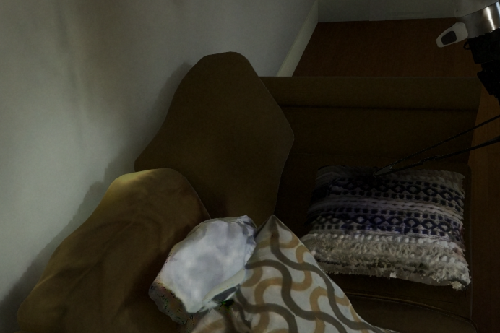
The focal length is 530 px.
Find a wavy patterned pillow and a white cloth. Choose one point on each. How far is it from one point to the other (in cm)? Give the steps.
Wavy patterned pillow: pixel (293, 331), depth ≈ 118.3 cm
White cloth: pixel (199, 271), depth ≈ 123.9 cm
Gap across the image ≈ 24.8 cm
Depth gap = 123.9 - 118.3 = 5.6 cm
Straight-line distance = sqrt(gap across the image^2 + depth gap^2) = sqrt(24.8^2 + 5.6^2) = 25.4 cm
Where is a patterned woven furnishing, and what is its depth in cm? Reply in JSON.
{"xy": [348, 239], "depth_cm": 144.0}
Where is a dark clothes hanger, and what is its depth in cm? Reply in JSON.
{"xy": [383, 173], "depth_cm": 114.3}
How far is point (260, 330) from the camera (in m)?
1.185
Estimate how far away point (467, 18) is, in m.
1.047
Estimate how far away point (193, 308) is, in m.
1.206
